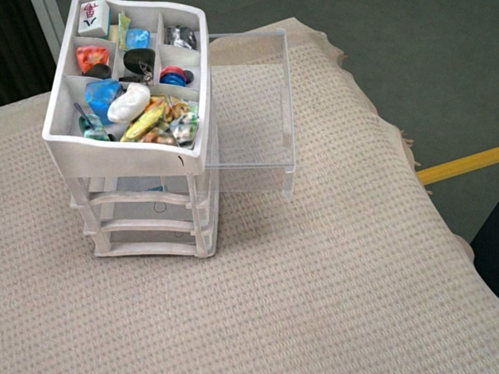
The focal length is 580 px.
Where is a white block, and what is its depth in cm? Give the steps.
Position in the image: (100, 12)
Opposite edges: (80, 17), (109, 19)
Apparent size = √((109 − 80)² + (19 − 17)²) = 29 px
True size ≈ 3.3 cm
Distance = focal length × true size / apparent size = 580 × 3.3 / 29 = 66.0 cm
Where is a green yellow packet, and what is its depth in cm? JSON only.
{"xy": [123, 23], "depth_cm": 66.4}
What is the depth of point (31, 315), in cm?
71.8
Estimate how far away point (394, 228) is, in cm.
74.5
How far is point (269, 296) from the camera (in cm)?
70.8
